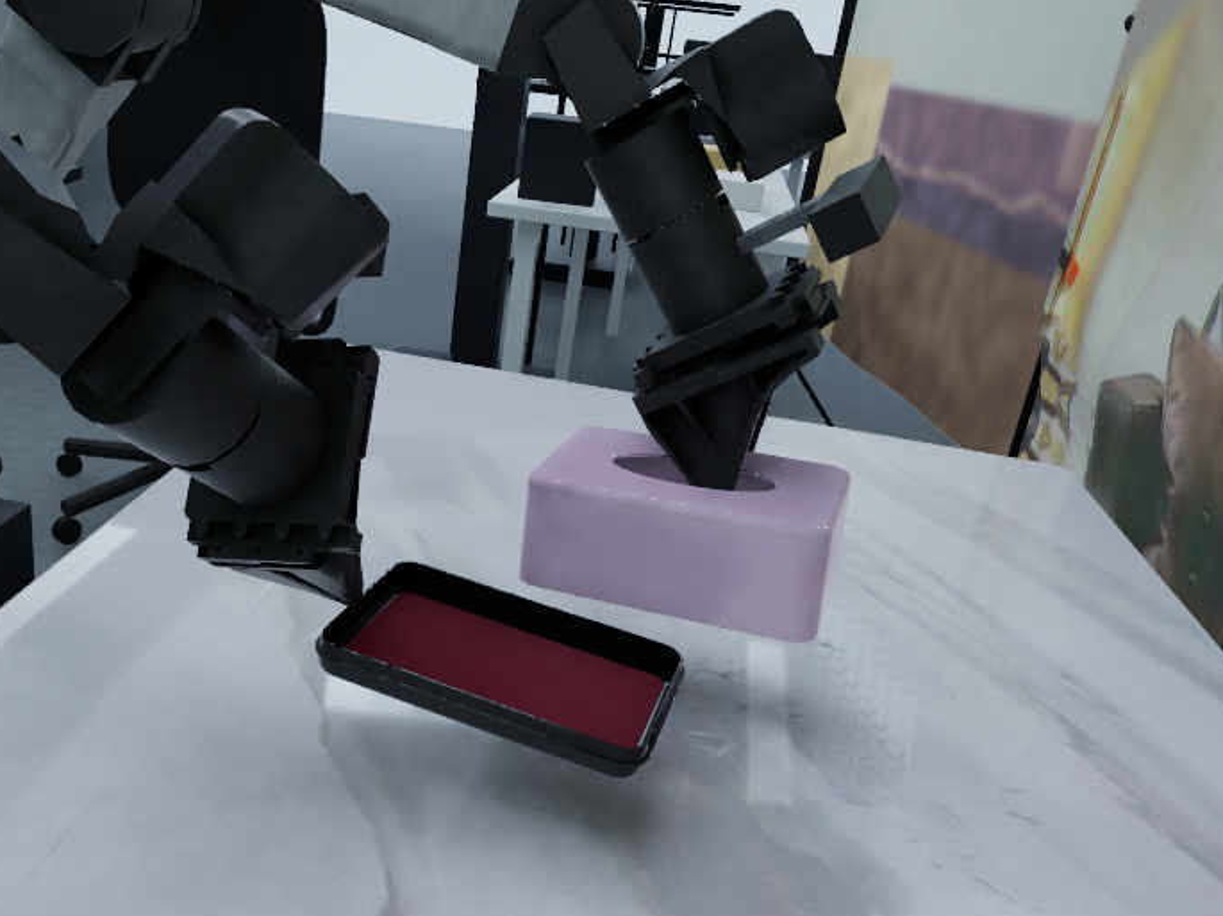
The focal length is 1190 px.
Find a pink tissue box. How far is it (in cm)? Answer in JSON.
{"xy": [677, 547], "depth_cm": 61.5}
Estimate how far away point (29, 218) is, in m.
0.37
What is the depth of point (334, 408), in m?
0.51
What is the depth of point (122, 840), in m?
0.53
